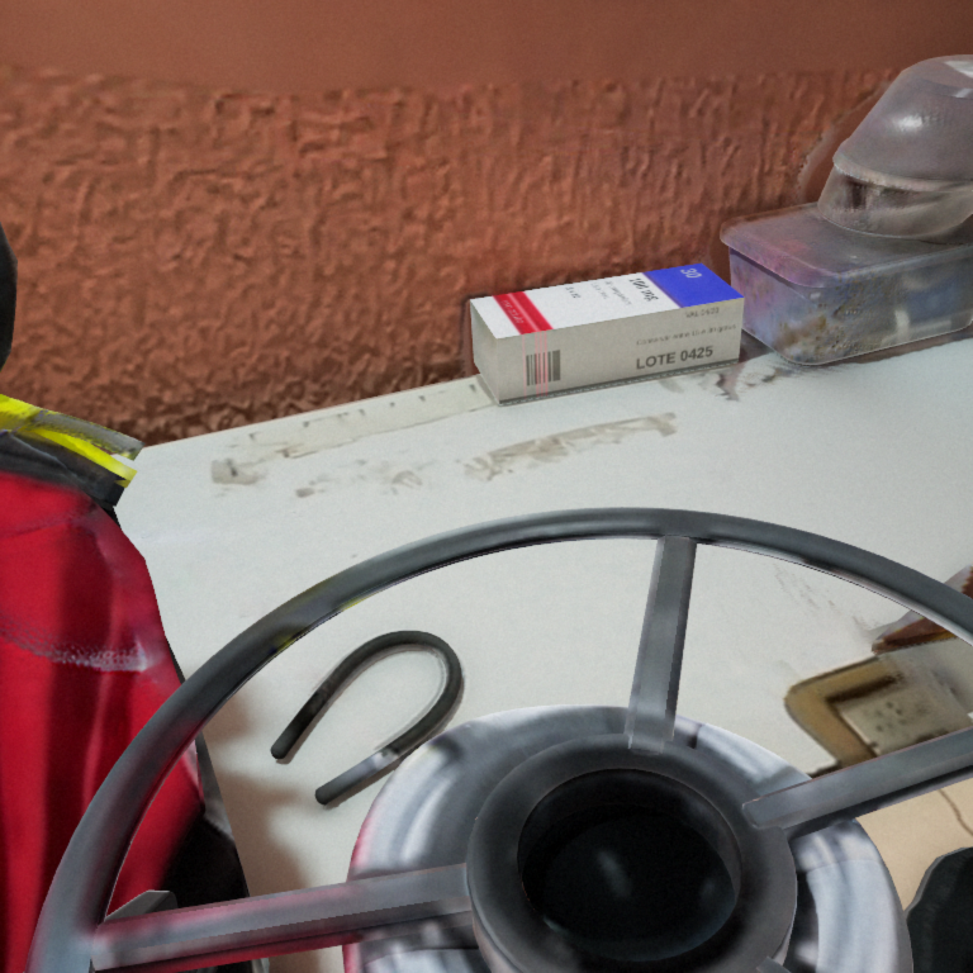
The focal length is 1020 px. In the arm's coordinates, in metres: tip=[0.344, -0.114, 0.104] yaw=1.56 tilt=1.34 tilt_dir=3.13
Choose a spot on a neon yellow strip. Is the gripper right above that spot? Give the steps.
Neon yellow strip: pixel (28, 416)
Going straight down, the gripper lands: below the image
Error right in the image ≈ -0.115 m
Error up in the image ≈ 0.123 m
Image right, in the arm's axes = (cos(yaw), sin(yaw)) = (cos(1.56), sin(1.56)) = (0.011, 1.000)
Image up, in the arm's axes = (-sin(yaw), cos(yaw)) = (-1.000, 0.011)
Move = error right * image right + error up * image up = -0.115 * (0.011, 1.000) + 0.123 * (-1.000, 0.011) = (-0.124, -0.114) m
Goal = tip + move = (0.344, -0.114) + (-0.124, -0.114) = (0.220, -0.228) m
Length of the move = sqrt((-0.124)^2 + (-0.114)^2) = 0.168 m
Lined up (within 0.02 m)? 0.168 >= 0.02, so no
